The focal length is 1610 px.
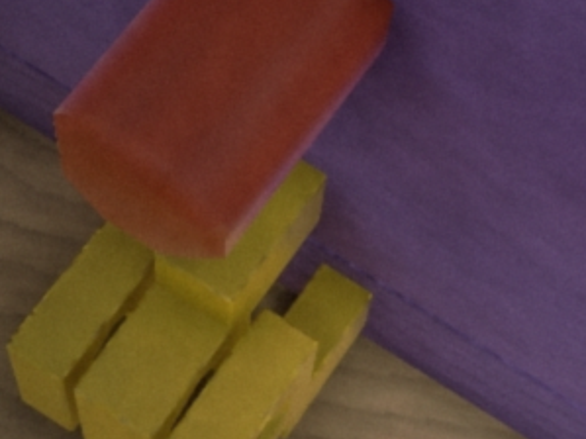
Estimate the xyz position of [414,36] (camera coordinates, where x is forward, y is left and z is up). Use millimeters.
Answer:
(126, -9, 14)

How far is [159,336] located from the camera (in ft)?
0.506

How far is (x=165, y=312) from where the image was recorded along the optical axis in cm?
15.5

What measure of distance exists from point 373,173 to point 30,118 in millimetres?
55

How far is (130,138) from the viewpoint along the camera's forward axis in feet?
0.371

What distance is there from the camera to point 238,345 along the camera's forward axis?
0.506 ft

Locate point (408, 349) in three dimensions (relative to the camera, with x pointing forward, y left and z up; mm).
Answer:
(177, -13, -14)

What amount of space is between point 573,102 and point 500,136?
0.011 m

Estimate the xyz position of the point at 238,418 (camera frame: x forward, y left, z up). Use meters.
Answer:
(0.151, 0.005, -0.019)

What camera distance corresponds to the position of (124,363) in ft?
0.502

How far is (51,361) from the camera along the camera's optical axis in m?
0.153

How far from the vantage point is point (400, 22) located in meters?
0.125

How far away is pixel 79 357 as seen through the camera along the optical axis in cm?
15.3

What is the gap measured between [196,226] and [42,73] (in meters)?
0.065

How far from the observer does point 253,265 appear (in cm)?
15.0
